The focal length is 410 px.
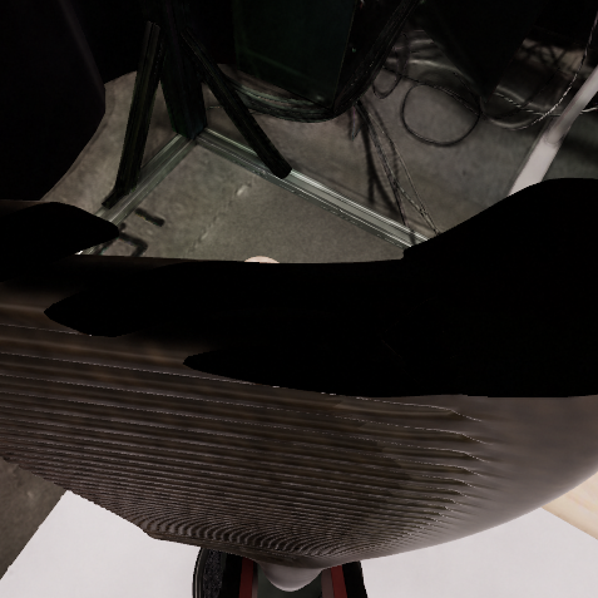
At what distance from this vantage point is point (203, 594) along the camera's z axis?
0.186 m

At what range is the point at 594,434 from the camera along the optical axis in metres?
0.017

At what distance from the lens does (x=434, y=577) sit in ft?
0.914

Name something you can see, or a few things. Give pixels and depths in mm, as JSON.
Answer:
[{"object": "dark brown comb", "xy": [582, 351], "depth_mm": 23}]

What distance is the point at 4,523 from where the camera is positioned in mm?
776

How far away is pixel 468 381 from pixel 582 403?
12mm

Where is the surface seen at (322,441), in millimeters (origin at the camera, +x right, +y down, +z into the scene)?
(1, 9, 23)

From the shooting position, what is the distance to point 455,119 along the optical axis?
150.3 cm

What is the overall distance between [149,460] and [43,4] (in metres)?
1.261

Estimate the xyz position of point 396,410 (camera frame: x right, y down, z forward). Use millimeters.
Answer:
(4, 6, 19)

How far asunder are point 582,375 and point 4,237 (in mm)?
31

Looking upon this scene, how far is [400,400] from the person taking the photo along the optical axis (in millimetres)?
17

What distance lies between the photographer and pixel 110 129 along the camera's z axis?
54.10 inches

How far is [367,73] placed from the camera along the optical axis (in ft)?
4.789

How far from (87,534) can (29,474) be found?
76.0 cm
